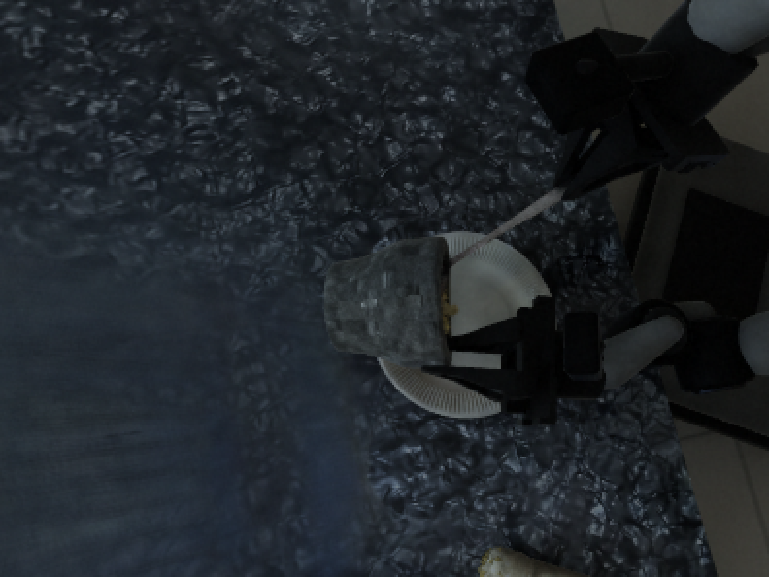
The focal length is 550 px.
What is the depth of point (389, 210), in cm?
57.4
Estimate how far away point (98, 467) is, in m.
0.488
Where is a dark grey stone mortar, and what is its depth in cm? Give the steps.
Location: (371, 307)
Edges: (385, 247), (389, 361)
Apparent size = sqrt((389 - 385)**2 + (361 - 247)**2) = 114 px
True size ~ 9.0 cm
Depth = focal length * true size / apparent size = 550 * 9.0 / 114 = 43.4 cm
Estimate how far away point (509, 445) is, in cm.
53.1
